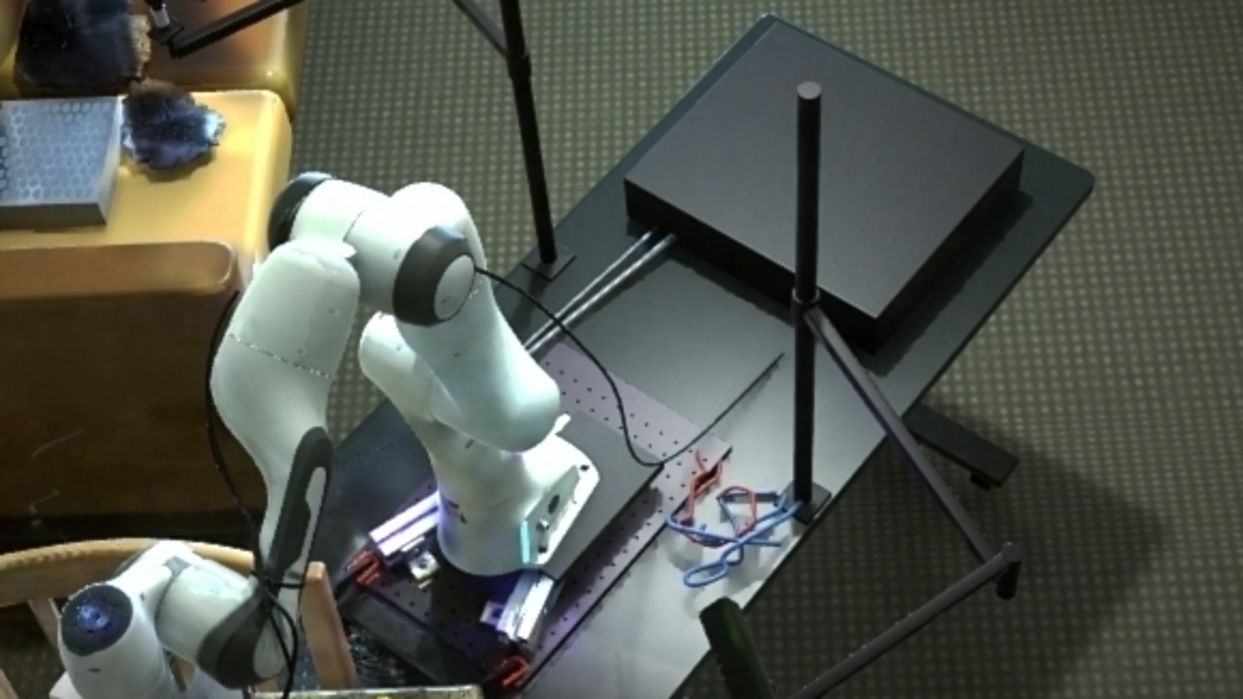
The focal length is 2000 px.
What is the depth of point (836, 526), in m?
3.491
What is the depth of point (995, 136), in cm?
288.1
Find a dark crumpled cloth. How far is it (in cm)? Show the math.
Position in the image: (93, 20)
Edges: (19, 31), (149, 45)
Apparent span = √((149 - 19)² + (45 - 31)²) = 131 px
Physical span ≈ 23.6 cm
Depth = focal length · physical span / apparent span = 2000 · 23.6 / 131 = 360.3 cm
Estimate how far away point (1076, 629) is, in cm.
335.8
